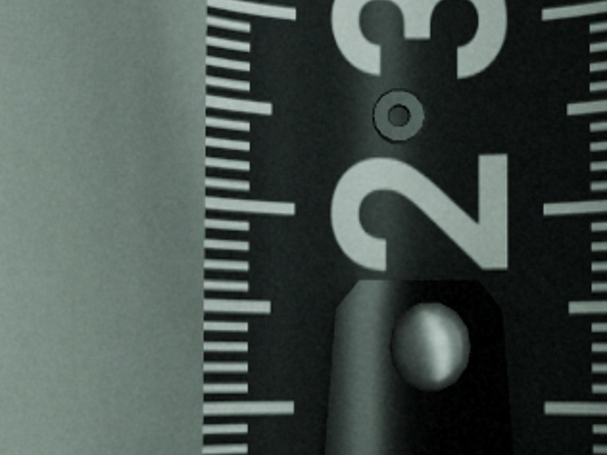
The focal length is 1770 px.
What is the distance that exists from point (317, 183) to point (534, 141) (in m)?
0.011

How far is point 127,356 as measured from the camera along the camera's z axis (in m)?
0.160

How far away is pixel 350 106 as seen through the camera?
9.1cm

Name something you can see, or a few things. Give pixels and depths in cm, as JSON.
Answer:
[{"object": "black tape measure", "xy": [481, 406], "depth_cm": 8.9}]

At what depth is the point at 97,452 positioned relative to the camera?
159 millimetres

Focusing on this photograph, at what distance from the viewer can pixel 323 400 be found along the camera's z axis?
8.9cm

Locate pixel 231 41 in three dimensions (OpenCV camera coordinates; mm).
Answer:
(-4, -9, 88)

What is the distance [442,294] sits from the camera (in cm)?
9.0

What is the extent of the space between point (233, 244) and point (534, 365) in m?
0.016

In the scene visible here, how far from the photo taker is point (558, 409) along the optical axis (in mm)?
88

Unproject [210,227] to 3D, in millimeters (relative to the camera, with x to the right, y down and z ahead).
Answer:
(-5, 0, 86)

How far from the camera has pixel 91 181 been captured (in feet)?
0.531

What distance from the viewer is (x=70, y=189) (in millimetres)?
162
